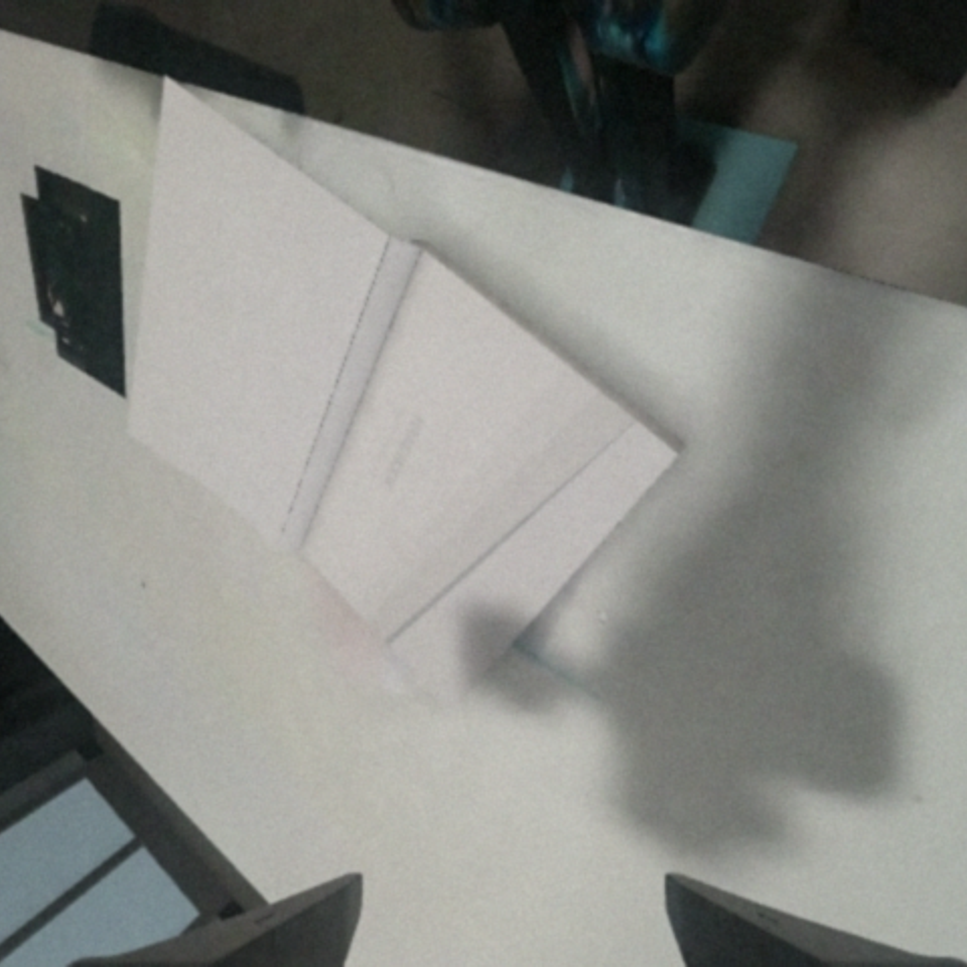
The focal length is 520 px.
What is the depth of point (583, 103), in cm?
58.6
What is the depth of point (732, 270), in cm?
18.7
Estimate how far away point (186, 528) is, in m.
0.44
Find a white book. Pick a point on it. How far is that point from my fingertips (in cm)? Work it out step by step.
Where the fingertips would meet: at (513, 886), depth ≈ 15.1 cm
White book: at (409, 514), depth ≈ 28.5 cm
Forward = object depth - fingertip depth = 28.5 - 15.1 = 13.4 cm
Right of the fingertips ≈ -5.5 cm
Down from the fingertips ≈ -10.0 cm
Straight-line distance = √(forward² + right² + down²) = √(13.4² + (-5.5)² + (-10.0)²) = 17.6 cm
